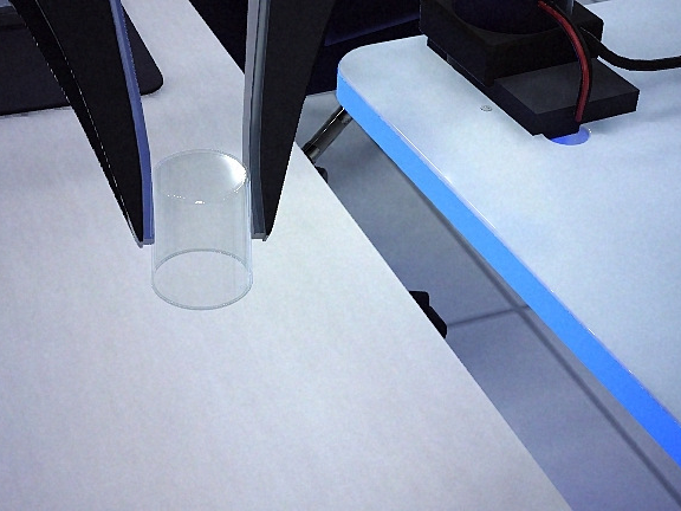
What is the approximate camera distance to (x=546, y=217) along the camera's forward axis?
0.572 metres

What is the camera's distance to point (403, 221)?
1.865m

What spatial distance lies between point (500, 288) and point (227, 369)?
1.314 m

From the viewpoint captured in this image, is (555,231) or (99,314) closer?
(99,314)

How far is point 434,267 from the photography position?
1.781m

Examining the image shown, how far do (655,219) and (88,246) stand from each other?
0.242 metres

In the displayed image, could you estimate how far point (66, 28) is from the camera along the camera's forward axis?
0.244 m

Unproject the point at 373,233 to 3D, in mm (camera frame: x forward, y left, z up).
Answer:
(1838, -45, 30)

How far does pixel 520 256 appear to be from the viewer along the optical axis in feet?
1.798

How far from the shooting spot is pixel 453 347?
165.0 centimetres

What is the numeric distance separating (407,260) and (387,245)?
0.140 ft

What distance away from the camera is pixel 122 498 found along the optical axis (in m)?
0.412

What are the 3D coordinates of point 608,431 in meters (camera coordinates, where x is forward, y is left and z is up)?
(1.542, -0.310, -0.204)

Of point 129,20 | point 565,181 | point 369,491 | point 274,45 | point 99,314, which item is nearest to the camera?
point 274,45

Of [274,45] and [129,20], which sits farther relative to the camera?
[129,20]

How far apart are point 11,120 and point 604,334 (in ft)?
0.910

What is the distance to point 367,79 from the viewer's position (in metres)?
0.663

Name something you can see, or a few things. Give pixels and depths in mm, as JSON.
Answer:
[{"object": "clear cylinder", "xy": [222, 265], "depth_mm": 254}]
